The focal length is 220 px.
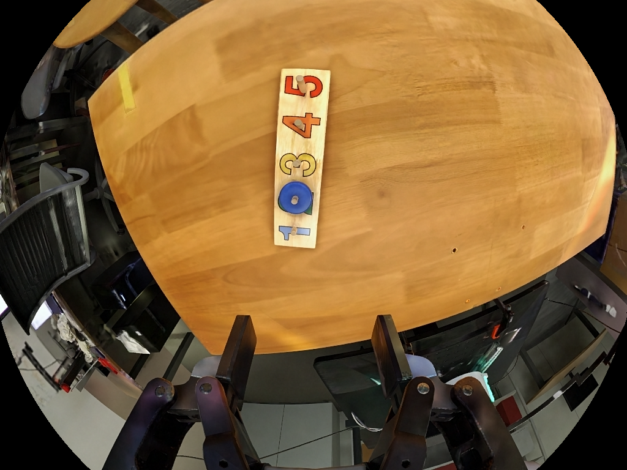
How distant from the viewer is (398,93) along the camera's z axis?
210mm

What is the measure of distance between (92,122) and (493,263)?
0.751m

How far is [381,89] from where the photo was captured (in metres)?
0.210

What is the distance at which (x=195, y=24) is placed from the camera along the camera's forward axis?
0.556 feet

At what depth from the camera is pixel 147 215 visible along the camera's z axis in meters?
0.289

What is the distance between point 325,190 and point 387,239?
0.106 meters

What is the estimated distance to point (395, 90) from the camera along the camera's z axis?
0.685 feet

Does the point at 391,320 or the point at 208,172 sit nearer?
the point at 391,320

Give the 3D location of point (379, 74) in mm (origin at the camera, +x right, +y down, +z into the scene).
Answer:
(75, -183, 202)

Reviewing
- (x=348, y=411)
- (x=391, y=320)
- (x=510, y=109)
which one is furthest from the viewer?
(x=348, y=411)

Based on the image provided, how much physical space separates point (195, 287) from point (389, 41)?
463 mm

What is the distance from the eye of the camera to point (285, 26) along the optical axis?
17.9 centimetres

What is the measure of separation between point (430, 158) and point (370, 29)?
0.177 meters

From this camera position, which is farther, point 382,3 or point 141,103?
point 141,103

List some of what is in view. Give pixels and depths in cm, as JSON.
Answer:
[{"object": "blue disk", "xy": [294, 208], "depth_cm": 25.4}]

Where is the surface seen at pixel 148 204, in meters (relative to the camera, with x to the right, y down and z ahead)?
(-0.258, -0.048, 0.281)

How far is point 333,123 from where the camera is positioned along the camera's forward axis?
23.1 centimetres

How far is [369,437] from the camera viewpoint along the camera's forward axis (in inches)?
28.30
